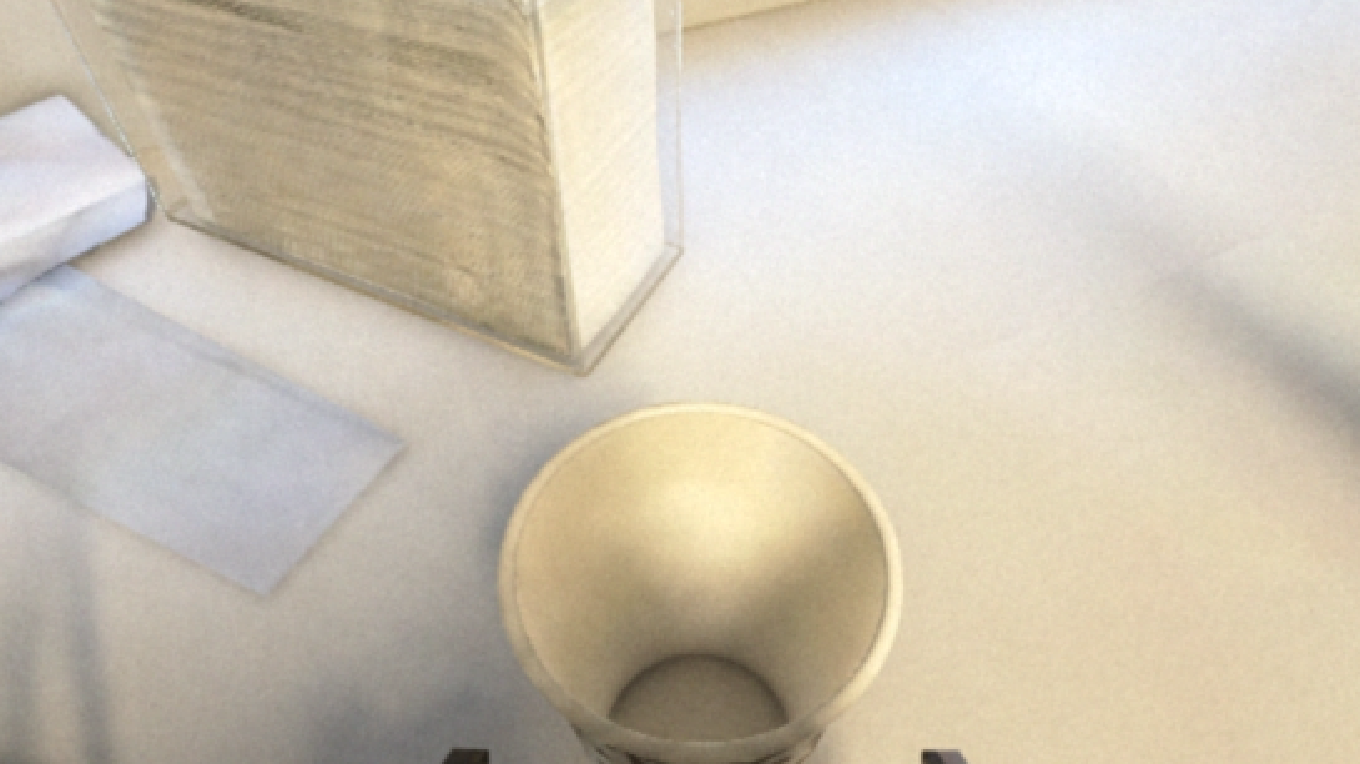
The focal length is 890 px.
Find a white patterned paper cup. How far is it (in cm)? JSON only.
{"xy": [684, 690], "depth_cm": 28.0}
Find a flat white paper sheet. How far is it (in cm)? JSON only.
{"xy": [121, 445], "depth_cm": 35.8}
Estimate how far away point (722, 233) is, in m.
0.462
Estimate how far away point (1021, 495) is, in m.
0.345
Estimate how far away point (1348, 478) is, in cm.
35.1
